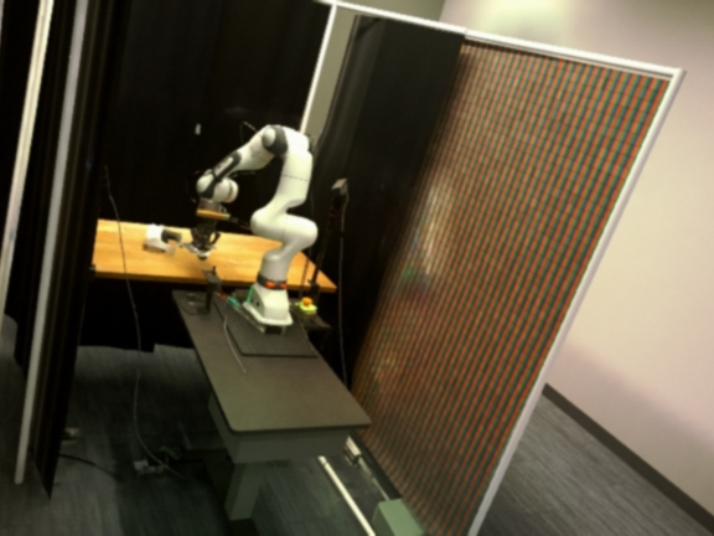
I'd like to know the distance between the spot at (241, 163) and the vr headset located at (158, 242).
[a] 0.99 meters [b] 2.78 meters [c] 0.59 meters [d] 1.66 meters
[c]
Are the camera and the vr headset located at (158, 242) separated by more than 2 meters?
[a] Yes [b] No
[a]
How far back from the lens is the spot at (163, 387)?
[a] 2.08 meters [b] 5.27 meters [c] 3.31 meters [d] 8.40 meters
[c]
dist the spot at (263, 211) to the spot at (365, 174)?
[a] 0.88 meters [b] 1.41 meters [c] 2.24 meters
[a]
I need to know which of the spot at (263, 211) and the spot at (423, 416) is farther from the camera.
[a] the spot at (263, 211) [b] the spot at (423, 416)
[b]
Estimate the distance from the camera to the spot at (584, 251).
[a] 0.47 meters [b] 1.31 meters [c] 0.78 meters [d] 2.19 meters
[d]
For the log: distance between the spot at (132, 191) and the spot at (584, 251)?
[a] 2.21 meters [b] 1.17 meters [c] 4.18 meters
[a]
